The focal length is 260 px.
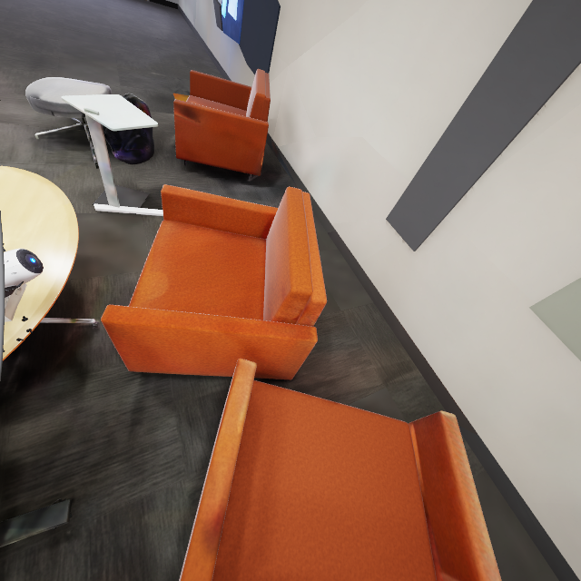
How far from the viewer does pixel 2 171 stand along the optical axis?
4.045 feet

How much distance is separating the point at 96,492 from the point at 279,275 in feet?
3.74

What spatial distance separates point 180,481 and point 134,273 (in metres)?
1.22

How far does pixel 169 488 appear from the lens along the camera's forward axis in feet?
3.68

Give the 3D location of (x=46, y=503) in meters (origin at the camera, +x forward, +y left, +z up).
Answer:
(1.001, 0.930, -0.813)

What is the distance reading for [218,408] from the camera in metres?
1.36

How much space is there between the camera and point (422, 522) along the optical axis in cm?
92.3

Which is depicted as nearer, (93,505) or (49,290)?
(49,290)

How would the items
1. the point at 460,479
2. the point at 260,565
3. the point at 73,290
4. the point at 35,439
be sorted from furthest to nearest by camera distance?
the point at 73,290 > the point at 35,439 > the point at 460,479 > the point at 260,565

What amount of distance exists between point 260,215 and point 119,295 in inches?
38.81

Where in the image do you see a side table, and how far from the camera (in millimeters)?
(120, 197), 2077 millimeters

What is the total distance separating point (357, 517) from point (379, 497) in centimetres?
11.1

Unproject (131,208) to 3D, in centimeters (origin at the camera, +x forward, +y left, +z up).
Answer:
(201.6, 122.4, 63.1)

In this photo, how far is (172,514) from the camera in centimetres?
107.6

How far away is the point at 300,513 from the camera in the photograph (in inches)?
33.22

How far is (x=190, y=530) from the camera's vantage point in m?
1.06

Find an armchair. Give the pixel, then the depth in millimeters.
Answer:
[182, 346], 1017 millimeters

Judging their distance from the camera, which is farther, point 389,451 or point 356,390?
point 356,390

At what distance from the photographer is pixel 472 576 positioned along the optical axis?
74.4 cm
